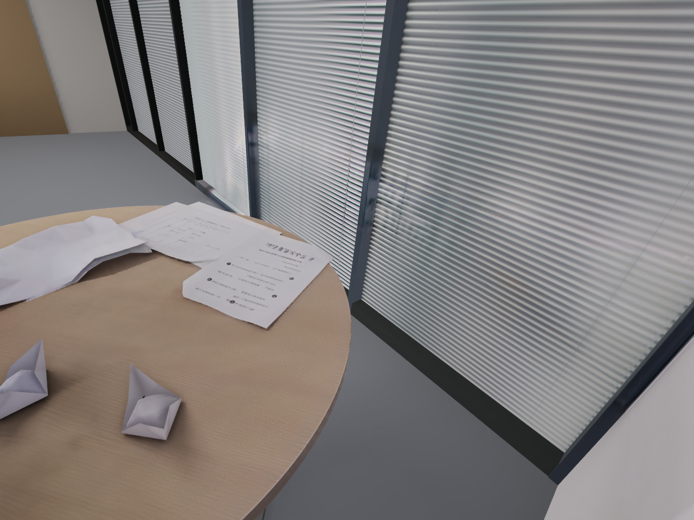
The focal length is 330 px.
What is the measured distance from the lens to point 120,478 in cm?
33.5

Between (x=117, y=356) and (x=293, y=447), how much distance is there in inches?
11.19

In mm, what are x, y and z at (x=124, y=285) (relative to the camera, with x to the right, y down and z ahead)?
(-401, 46, 590)

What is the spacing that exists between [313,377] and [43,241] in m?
0.646

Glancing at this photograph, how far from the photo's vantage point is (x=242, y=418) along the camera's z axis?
1.318 feet

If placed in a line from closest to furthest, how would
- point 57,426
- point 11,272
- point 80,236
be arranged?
point 57,426 → point 11,272 → point 80,236

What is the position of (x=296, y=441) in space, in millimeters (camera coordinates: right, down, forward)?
(-59, 214, 384)

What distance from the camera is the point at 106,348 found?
0.470 meters

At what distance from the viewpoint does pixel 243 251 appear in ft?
2.362

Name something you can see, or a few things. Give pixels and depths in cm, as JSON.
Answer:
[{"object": "white printed instruction sheet", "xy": [256, 283], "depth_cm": 63.2}, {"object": "creased sheet", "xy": [39, 267], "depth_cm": 60.0}]

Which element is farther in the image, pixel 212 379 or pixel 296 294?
pixel 296 294

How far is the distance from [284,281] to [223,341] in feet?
0.583

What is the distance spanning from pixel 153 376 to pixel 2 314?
28.6 cm

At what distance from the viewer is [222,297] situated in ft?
1.921

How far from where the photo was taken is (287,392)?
439 millimetres

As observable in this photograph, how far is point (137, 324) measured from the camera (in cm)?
51.3

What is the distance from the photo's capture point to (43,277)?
581 mm

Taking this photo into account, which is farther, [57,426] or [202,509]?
[57,426]
